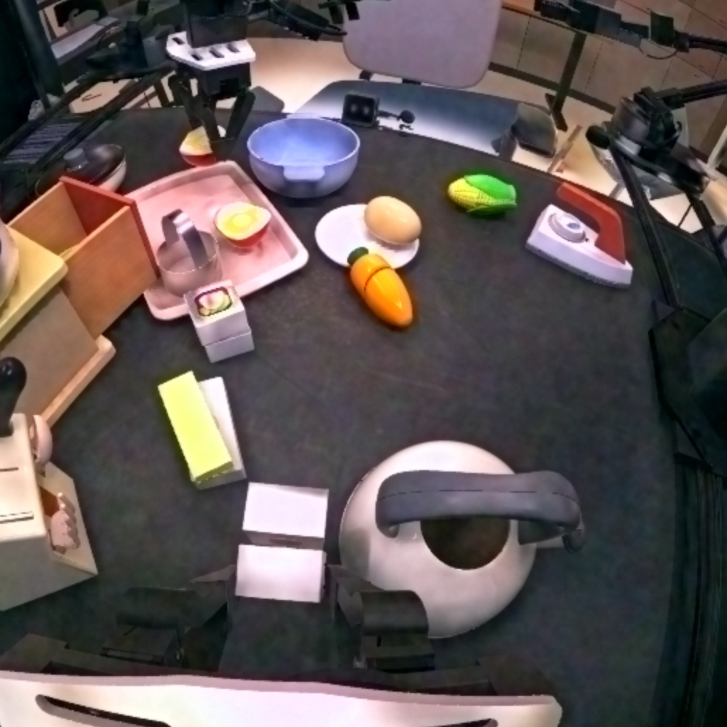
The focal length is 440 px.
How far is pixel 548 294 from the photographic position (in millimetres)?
416

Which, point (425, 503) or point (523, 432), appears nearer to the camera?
point (425, 503)

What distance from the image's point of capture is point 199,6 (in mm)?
257

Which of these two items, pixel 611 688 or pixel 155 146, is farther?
pixel 155 146

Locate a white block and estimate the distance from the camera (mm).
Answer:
(257, 569), 166 mm

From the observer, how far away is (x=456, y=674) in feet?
0.31

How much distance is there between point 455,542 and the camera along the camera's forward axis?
0.27m

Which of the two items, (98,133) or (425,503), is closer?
(425,503)

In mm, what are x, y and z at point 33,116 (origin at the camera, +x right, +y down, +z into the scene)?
(-579, -483, 556)

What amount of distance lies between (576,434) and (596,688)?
20.1cm

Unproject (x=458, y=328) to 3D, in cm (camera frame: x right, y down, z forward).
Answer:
(8.2, -3.1, 37.6)

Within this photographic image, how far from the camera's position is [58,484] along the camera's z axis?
22.7 cm

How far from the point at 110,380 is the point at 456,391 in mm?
278

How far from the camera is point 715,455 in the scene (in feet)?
1.03

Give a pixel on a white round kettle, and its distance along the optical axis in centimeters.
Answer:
(421, 493), 18.3 centimeters

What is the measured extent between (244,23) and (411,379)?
0.34 meters

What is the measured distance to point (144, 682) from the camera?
0.07 meters

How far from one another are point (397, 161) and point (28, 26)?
2.564ft

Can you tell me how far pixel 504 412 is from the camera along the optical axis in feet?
1.10
